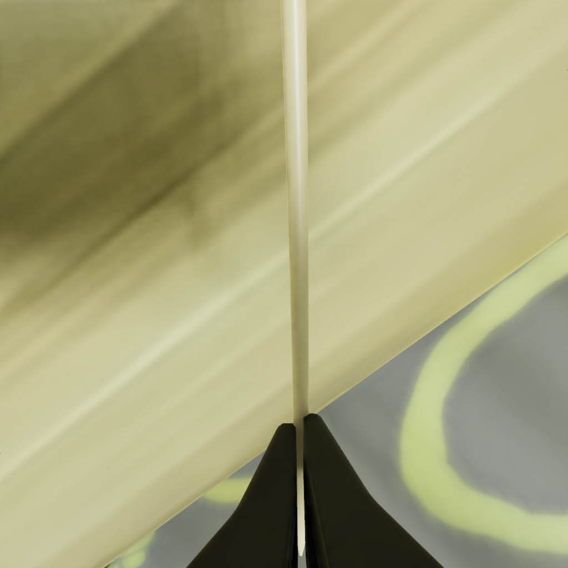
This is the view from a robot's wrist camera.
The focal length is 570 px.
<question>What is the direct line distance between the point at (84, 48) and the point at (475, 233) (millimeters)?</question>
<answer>Somewhere around 164 mm.</answer>
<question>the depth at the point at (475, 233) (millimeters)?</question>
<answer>235 mm, roughly.</answer>
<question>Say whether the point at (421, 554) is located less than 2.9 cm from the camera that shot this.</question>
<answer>no</answer>
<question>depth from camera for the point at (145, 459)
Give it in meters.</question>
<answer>I'd say 0.246 m.</answer>
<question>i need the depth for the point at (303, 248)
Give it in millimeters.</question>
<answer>Close to 85 mm.</answer>
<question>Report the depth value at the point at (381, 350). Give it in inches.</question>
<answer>The camera is 10.3 in from the point at (381, 350).</answer>
